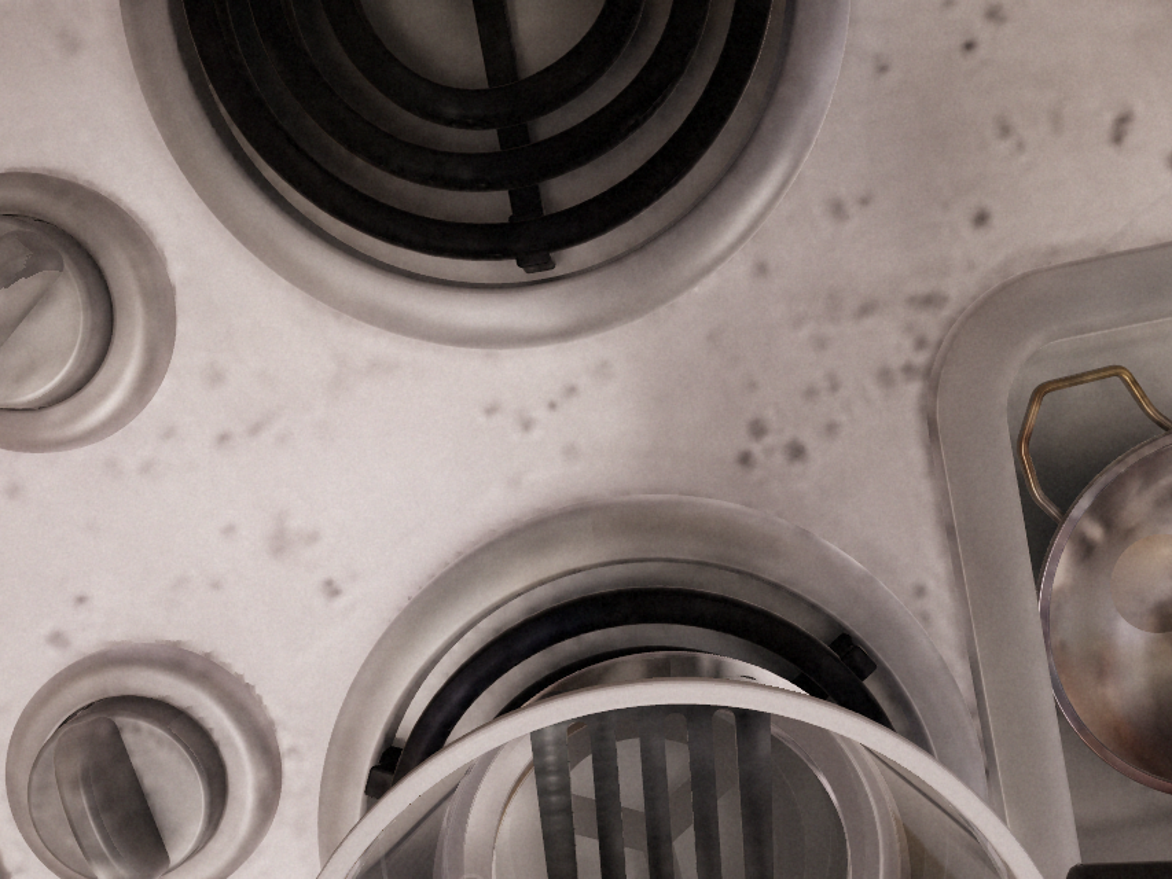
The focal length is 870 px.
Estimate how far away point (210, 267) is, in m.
0.172
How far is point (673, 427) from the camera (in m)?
0.176
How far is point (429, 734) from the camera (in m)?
0.161
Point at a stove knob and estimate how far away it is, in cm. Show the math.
Pixel: (117, 757)
Opposite edges: (27, 787), (224, 787)
Apparent span = 224 - 27 = 197 px
Real span ≈ 3.6 cm
Depth = focal length * real span / apparent span = 870 * 3.6 / 197 = 15.9 cm
